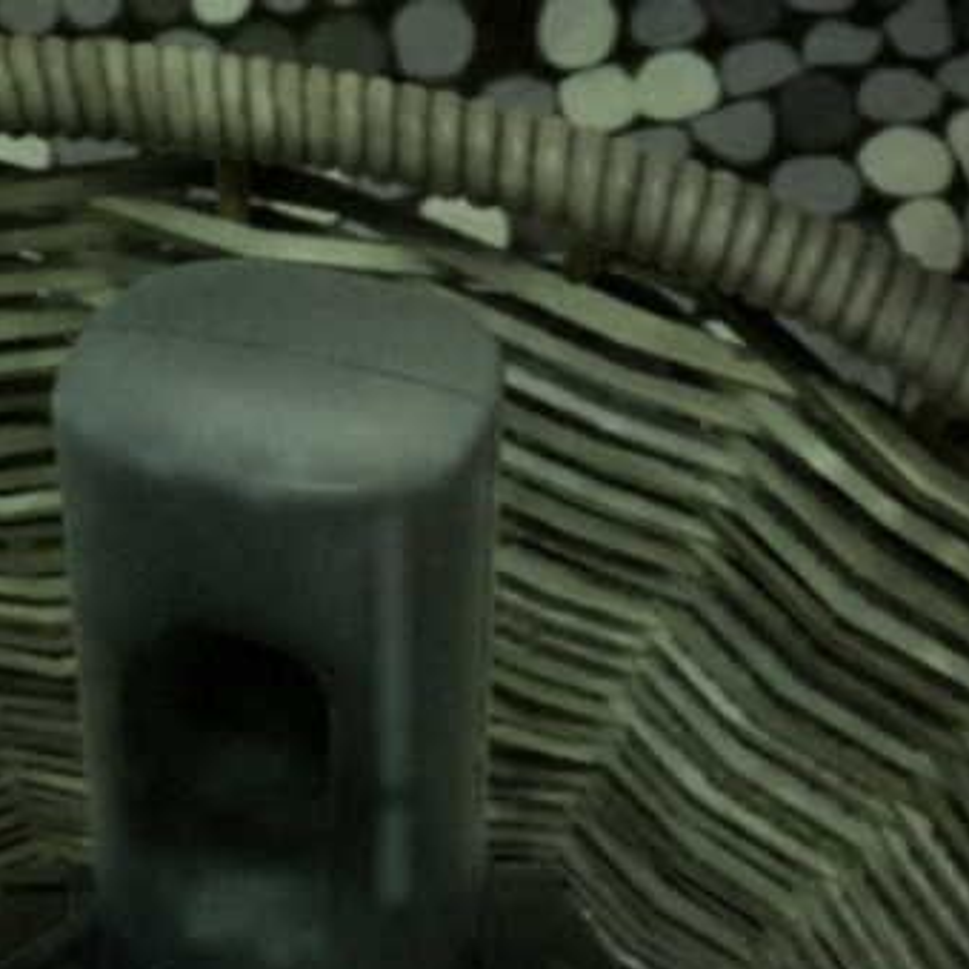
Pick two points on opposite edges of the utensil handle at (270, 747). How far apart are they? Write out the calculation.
Physical span ≈ 2.1 cm
Opposite edges: (82, 747), (488, 747)
Span in pixels = 488 - 82 = 406 px
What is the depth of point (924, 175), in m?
0.521
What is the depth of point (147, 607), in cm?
7.2
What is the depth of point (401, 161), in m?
0.146
